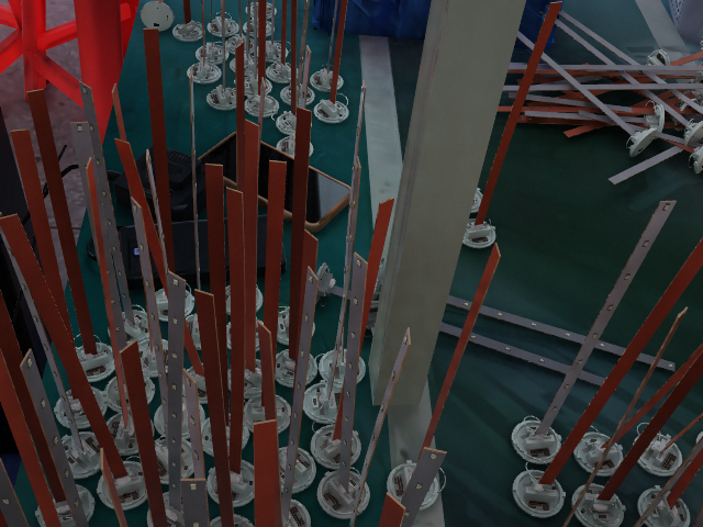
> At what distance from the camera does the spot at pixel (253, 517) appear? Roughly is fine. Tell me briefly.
About 65 centimeters from the camera.
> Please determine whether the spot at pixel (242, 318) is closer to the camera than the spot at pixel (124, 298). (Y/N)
Y
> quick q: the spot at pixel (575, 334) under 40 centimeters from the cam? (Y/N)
N
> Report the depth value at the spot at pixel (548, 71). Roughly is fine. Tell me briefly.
108 centimeters from the camera.
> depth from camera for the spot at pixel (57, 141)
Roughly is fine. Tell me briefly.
I'd estimate 206 centimeters.
